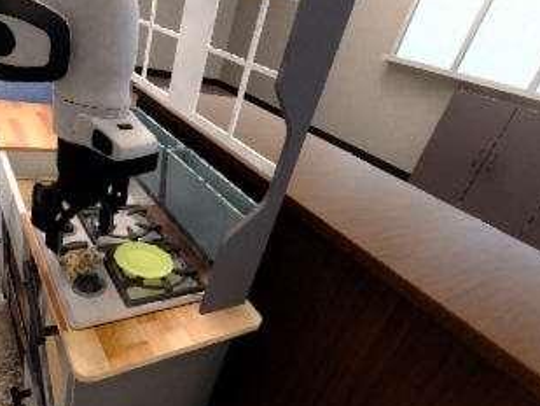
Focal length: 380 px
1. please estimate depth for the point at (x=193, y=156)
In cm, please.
I'd estimate 69.5 cm.
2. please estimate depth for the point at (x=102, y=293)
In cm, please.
I'd estimate 50.8 cm.
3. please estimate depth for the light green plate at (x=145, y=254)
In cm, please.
I'd estimate 58.6 cm.
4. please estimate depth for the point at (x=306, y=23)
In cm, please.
I'd estimate 42.1 cm.
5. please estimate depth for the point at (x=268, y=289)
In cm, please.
I'd estimate 78.0 cm.
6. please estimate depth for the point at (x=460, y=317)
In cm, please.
I'd estimate 50.9 cm.
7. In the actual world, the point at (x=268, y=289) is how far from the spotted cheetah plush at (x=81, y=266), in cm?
roughly 38.9 cm
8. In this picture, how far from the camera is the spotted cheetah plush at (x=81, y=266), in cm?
I'd estimate 51.2 cm.
